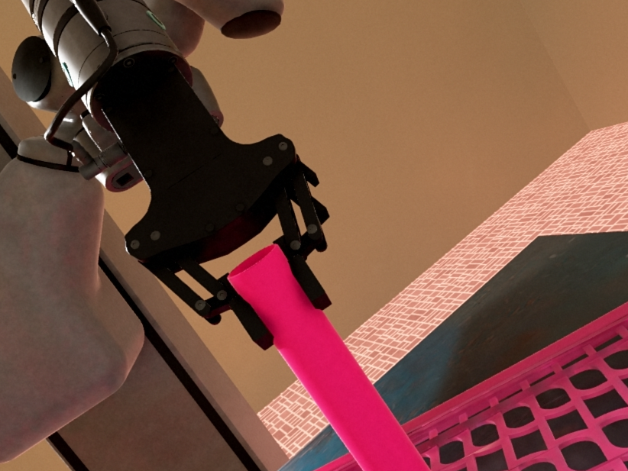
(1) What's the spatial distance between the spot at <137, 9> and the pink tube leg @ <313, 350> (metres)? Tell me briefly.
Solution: Somewhere around 0.199 meters.
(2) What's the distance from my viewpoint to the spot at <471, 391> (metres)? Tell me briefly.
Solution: Depth: 0.558 meters.
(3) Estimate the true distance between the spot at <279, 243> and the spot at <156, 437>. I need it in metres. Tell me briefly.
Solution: It's about 0.720 meters.
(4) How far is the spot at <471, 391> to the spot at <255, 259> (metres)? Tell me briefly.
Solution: 0.348 meters or so.
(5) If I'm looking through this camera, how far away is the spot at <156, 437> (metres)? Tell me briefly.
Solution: I'd say 0.898 meters.
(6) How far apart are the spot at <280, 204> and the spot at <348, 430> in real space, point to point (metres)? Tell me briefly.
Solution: 0.104 meters or so.
